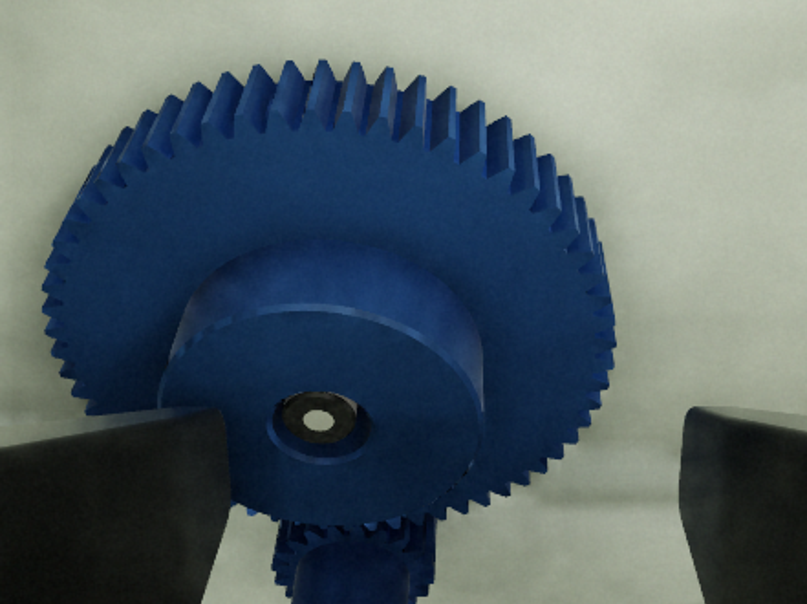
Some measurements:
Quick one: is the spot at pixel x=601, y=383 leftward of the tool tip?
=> Nope.
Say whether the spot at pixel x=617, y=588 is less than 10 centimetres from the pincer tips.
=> Yep.
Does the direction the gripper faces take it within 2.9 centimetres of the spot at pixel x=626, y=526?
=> Nope.
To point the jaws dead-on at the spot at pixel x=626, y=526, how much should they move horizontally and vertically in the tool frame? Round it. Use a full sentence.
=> In the gripper's frame, pointing the fingers straight at the spot at pixel x=626, y=526 calls for a shift of 2 centimetres to the right and 4 centimetres down.
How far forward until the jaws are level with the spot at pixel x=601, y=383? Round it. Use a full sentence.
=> Measured along the approach axis, the fingertips are short of the spot at pixel x=601, y=383 by 2 centimetres.
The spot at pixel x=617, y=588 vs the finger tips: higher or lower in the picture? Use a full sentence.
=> In the picture, the spot at pixel x=617, y=588 appears lower than the finger tips.
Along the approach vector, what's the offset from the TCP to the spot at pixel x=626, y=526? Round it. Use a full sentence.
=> Moving straight along its axis, the tool tip reaches the level of the spot at pixel x=626, y=526 after 5 centimetres.
